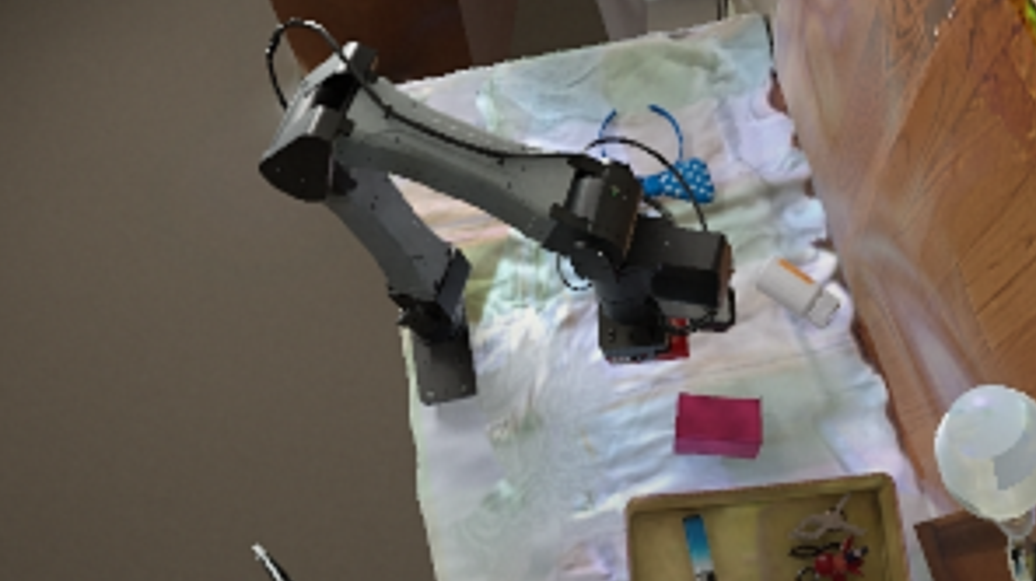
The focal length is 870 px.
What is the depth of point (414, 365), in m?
0.977
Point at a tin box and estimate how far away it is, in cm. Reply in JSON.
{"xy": [757, 523], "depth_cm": 90.9}
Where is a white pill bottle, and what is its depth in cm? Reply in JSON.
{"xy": [792, 285], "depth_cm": 100.4}
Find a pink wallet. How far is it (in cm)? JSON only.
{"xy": [726, 435], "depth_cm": 91.5}
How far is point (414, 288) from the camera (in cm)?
85.3
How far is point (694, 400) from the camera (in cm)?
96.0
